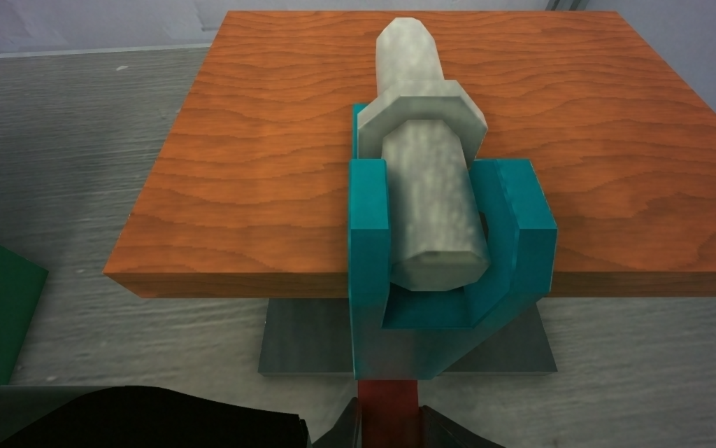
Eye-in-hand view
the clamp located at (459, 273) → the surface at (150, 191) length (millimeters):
70
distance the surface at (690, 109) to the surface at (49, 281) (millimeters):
316
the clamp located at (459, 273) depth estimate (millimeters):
40
